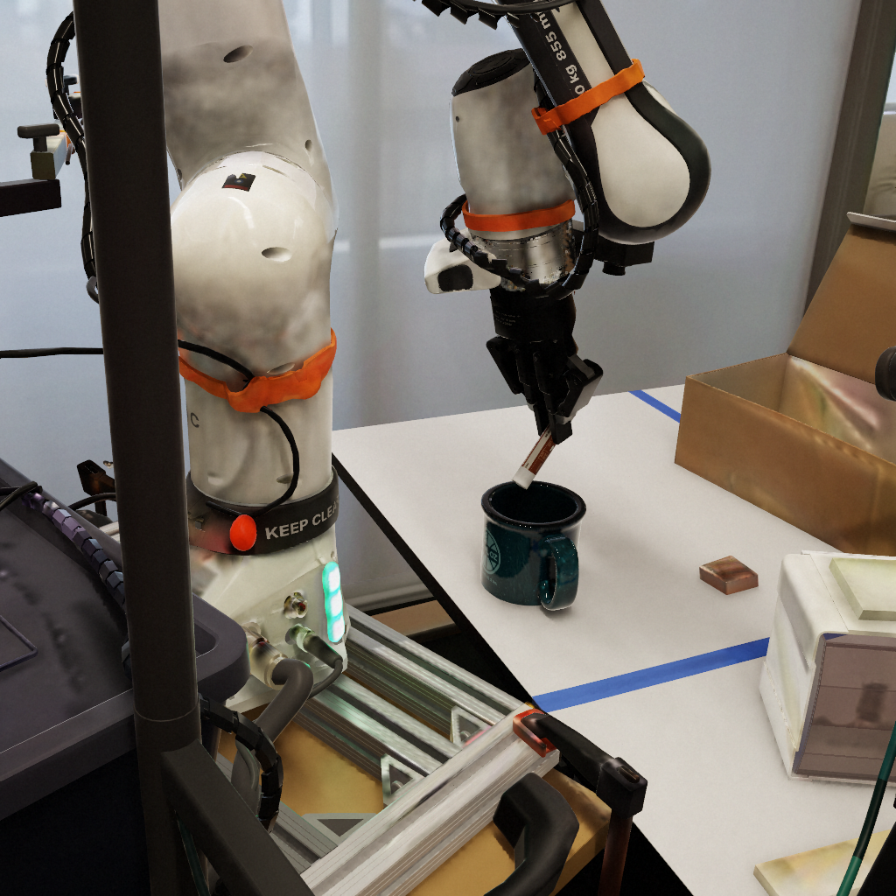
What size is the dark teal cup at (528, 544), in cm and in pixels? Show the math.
Physical span ≈ 13.1 cm
Opposite edges: (522, 605), (536, 480)
Apparent span = √((536 − 522)² + (605 − 480)²) = 126 px
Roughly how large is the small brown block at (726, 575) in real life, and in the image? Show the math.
Physical span ≈ 4.9 cm
Opposite edges: (705, 582), (750, 569)
Apparent span = √((750 − 705)² + (582 − 569)²) = 47 px
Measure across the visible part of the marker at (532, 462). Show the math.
Physical span ≈ 5.6 cm
Opposite edges: (518, 484), (551, 436)
Apparent span = √((551 − 518)² + (484 − 436)²) = 58 px
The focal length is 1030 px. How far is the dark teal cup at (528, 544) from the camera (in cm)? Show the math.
Distance from the camera = focal length × physical span ÷ apparent span = 1030 × 13.1 ÷ 126 = 107.1 cm
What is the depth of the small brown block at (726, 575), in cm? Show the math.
Distance from the camera = focal length × physical span ÷ apparent span = 1030 × 4.9 ÷ 47 = 107.4 cm
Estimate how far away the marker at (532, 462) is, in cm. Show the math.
Distance from the camera = focal length × physical span ÷ apparent span = 1030 × 5.6 ÷ 58 = 99.4 cm
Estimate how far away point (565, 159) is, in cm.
73.3
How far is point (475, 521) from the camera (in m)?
1.182
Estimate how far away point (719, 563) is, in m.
1.083
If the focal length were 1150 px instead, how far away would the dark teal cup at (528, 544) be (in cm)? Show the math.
Distance from the camera = focal length × physical span ÷ apparent span = 1150 × 13.1 ÷ 126 = 119.6 cm
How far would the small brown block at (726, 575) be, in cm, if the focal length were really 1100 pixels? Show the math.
Distance from the camera = focal length × physical span ÷ apparent span = 1100 × 4.9 ÷ 47 = 114.7 cm
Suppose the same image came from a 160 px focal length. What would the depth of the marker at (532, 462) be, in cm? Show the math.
Distance from the camera = focal length × physical span ÷ apparent span = 160 × 5.6 ÷ 58 = 15.4 cm
